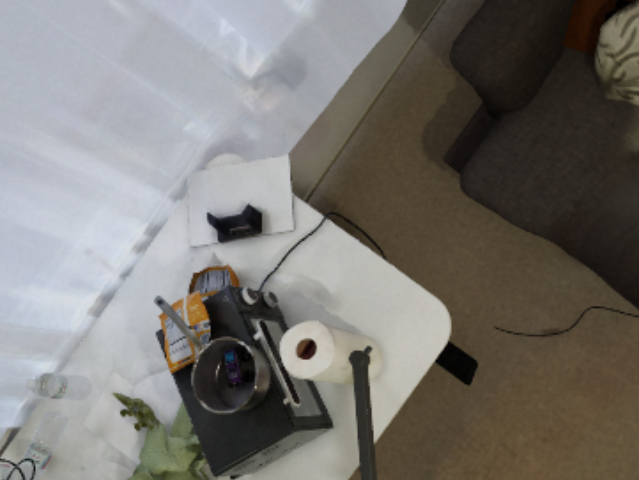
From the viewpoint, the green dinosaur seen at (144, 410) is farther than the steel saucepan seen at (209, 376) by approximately 26 cm.
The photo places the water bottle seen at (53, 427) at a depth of 205 cm.
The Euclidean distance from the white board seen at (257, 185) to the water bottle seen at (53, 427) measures 80 cm.
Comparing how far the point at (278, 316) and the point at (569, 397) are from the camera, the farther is the point at (569, 397).
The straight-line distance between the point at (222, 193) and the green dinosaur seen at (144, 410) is 57 cm.
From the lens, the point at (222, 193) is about 207 cm away.
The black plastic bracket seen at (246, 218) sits 200 cm from the camera.
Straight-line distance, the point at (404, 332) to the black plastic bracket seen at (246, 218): 49 cm.
